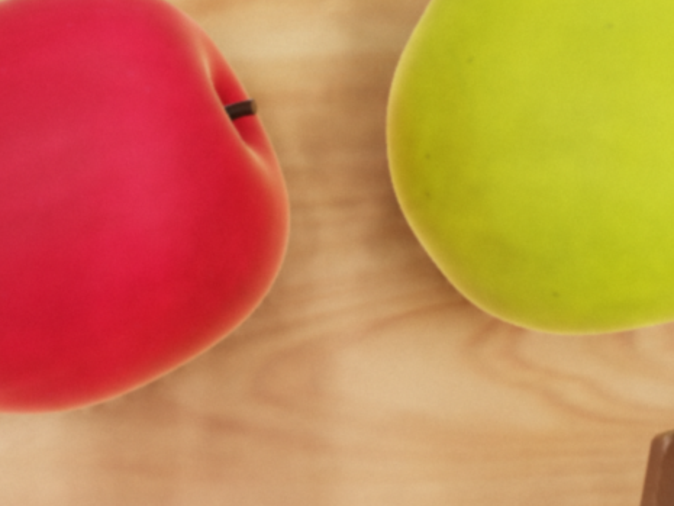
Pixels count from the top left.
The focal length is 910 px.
Point the gripper at pixel (192,32): going by the camera picture, up or down? Tell me briefly.
The gripper should go up.

Before approaching the green pear, how far must I move horizontally and vertically to be lined up? Tell me briefly.
Go 1.4 in right and 0.8 in up.

From the tips of the fingers, how far is it to the red fruit at (16,216)? Tell me briefly.
That's about 2.2 in.

Pixel (192,32) right of the gripper?
nope

What offset, measured in the gripper's frame, separates the fingertips from pixel (328,431)? Tell me briefly.
To get to pixel (328,431): 0.1 in right, 2.3 in down and 2.9 in forward.

Is the pointing axis of your fingers within 0.5 in of pixel (300,192)?
nope

